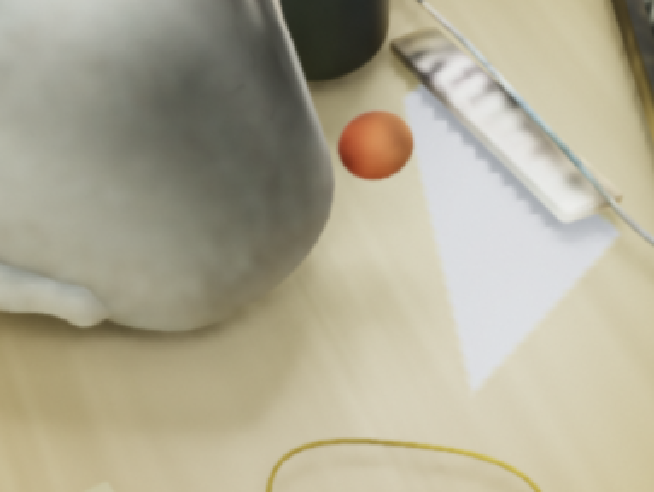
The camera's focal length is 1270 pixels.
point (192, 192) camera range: 50 centimeters.
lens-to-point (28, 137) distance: 49 centimeters.
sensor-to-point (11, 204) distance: 52 centimeters.
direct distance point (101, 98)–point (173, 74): 3 centimeters.
